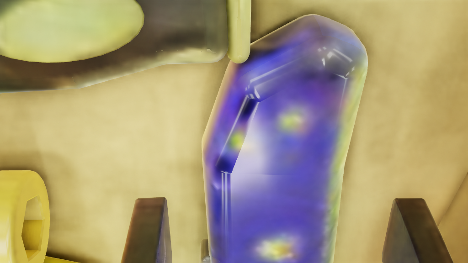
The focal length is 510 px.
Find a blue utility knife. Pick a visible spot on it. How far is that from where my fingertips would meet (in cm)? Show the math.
Where the fingertips would meet: pixel (273, 219), depth ≈ 13.0 cm
Blue utility knife: pixel (288, 172), depth ≈ 11.8 cm
Forward = object depth - fingertip depth = 11.8 - 13.0 = -1.2 cm
Right of the fingertips ≈ 0.2 cm
Down from the fingertips ≈ -1.3 cm
Total distance = √(forward² + right² + down²) = √((-1.2)² + 0.2² + (-1.3)²) = 1.8 cm
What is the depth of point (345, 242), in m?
0.159
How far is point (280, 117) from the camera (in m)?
0.110
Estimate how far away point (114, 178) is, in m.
0.139
